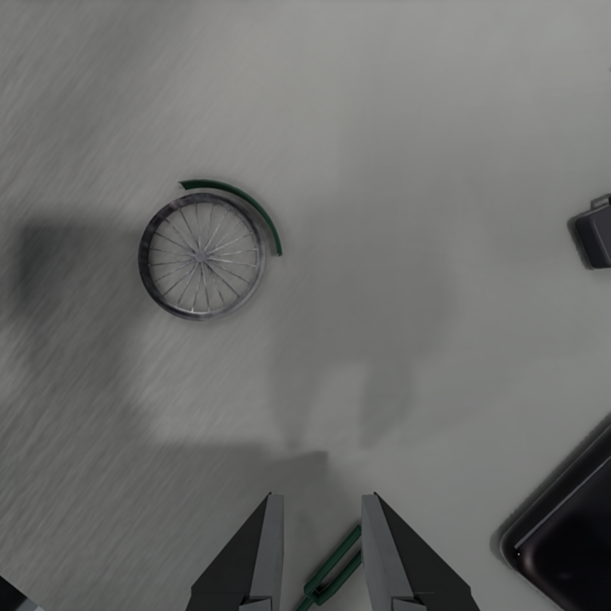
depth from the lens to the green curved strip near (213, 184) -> 137 millimeters.
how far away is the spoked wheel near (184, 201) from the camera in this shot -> 136 millimeters.
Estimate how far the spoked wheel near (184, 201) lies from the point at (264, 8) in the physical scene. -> 111 millimeters.
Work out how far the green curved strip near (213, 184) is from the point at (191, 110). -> 42 millimeters.
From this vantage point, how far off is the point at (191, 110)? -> 139 millimeters.
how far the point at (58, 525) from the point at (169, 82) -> 246 millimeters.
